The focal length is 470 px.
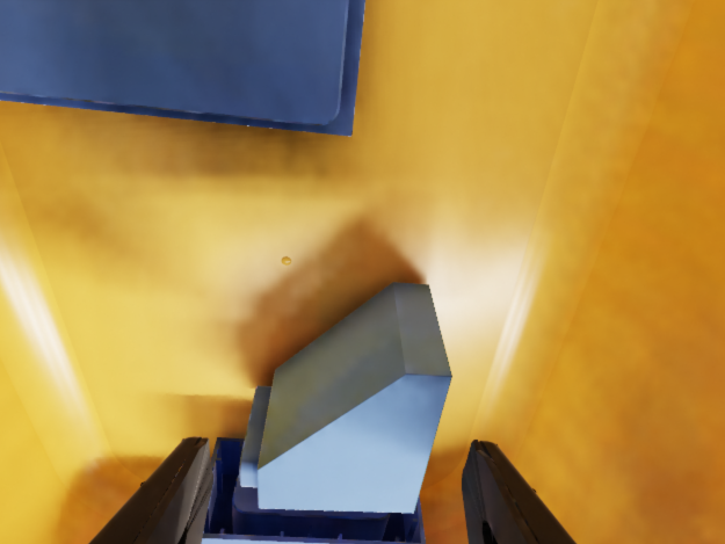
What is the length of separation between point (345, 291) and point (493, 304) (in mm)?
39

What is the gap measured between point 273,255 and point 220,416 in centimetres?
6.2

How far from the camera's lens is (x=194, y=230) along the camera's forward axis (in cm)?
11.0

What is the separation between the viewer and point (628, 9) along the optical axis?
0.087 metres

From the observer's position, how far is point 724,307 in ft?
0.256

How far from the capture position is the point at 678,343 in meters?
0.088

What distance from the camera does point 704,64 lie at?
7.9 centimetres

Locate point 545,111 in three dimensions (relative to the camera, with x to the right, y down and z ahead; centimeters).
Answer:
(3.8, -3.3, 9.8)

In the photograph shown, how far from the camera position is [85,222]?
10.9 cm

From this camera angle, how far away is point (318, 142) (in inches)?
3.92

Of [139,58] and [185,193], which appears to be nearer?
[139,58]

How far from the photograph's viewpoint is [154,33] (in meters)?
0.067

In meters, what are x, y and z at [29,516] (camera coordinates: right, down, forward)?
(-0.095, 0.070, 0.136)

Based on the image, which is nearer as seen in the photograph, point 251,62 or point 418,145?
point 251,62

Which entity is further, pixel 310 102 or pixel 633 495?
pixel 633 495

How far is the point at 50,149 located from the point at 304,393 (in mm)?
77
